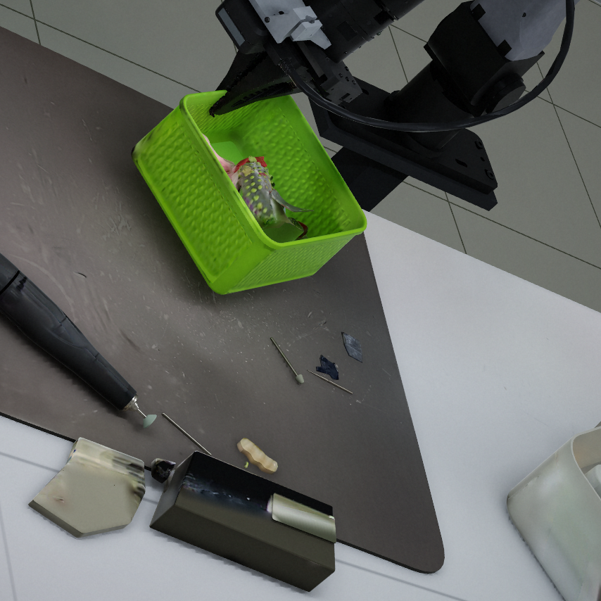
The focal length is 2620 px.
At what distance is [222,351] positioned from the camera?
194.2 cm

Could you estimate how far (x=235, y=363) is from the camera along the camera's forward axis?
1.944 metres

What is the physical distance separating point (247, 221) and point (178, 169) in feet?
0.236

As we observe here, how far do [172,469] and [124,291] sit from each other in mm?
169

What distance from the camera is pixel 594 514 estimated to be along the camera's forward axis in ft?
6.665

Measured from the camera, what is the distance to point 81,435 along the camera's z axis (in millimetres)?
1765

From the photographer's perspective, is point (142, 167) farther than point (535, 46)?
No

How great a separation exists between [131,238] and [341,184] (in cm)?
17.2

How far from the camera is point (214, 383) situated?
1909 mm

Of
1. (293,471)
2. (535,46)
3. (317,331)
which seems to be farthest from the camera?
(535,46)

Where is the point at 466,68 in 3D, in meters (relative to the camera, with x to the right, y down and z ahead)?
(0.142, -0.198, 2.235)

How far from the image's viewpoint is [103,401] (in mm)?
1805

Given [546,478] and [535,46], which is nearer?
[546,478]

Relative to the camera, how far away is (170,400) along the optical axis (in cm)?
185.9

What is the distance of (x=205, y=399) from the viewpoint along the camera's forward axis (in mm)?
1889

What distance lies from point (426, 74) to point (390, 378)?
1.098 feet

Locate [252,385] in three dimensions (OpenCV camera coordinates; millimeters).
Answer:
(-36, 63, 1942)
